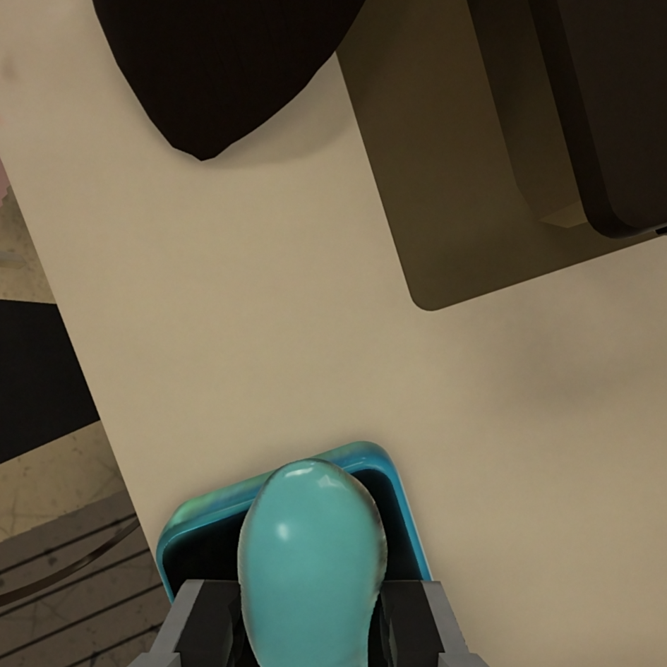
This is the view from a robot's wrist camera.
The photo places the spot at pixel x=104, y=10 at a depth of 7.4 centimeters.
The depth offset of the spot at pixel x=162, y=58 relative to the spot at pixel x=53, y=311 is -24.7 centimeters.
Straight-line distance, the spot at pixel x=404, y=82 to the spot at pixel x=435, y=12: 2.4 centimeters.
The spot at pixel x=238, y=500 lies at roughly 8.8 centimeters from the camera.
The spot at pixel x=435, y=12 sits 10.2 centimeters from the camera.
